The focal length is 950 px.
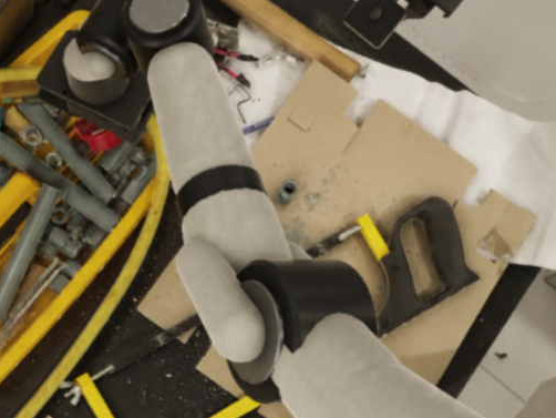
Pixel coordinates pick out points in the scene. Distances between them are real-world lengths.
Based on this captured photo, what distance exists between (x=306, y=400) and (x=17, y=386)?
0.479m

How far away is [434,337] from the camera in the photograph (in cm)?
101.8

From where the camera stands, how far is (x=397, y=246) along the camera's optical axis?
1015 millimetres

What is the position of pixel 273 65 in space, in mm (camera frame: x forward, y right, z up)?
(1077, -6, 161)

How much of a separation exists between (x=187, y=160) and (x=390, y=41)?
524 mm

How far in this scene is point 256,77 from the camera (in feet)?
3.504

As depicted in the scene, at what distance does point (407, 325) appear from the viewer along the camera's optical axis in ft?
3.333

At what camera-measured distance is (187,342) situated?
0.963 meters

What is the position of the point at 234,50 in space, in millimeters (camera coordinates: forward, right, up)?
(1037, -48, 172)

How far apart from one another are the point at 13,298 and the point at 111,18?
1.067 ft

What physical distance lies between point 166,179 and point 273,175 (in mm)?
135

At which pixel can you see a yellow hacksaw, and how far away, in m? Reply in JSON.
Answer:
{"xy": [441, 230], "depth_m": 1.032}

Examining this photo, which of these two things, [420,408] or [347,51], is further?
[347,51]

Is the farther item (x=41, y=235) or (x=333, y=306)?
(x=41, y=235)

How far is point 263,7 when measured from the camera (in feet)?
3.507

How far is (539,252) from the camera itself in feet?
3.456

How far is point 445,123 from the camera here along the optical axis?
109.5cm

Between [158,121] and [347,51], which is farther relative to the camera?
[347,51]
